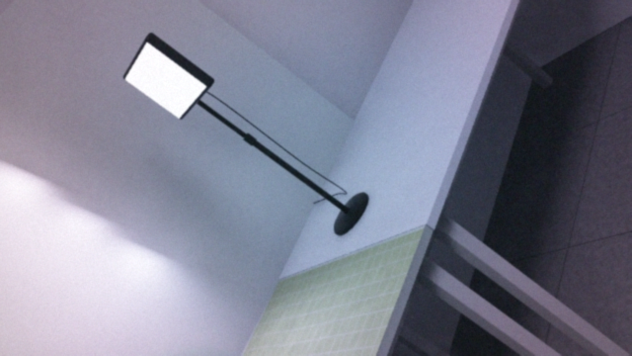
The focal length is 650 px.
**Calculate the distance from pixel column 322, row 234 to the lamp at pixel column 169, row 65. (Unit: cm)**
71 cm.

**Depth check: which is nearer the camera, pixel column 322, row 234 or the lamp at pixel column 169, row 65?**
The lamp at pixel column 169, row 65.

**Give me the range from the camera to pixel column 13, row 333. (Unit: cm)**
168 cm.

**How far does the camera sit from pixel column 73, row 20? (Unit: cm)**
204 cm.

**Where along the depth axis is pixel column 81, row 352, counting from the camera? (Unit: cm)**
175 cm.

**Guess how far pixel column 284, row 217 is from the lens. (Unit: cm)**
220 cm.

